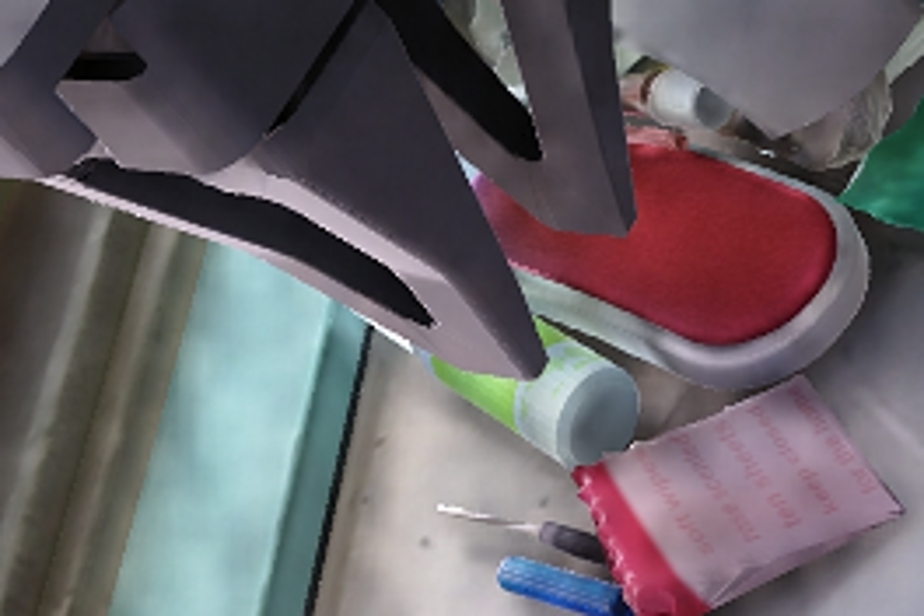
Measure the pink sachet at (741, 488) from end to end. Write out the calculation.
Real size ≈ 6.8 cm
Edge pixels: (606, 557), (850, 434)
Apparent size = √((850 − 606)² + (557 − 434)²) = 273 px
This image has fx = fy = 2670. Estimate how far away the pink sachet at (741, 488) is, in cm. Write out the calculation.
Distance = focal length × real size / apparent size = 2670 × 6.8 / 273 = 66.5 cm
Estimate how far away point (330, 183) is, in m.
0.273
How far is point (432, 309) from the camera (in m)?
0.320
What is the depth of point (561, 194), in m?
0.338
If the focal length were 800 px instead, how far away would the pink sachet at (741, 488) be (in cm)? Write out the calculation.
Distance = focal length × real size / apparent size = 800 × 6.8 / 273 = 19.9 cm
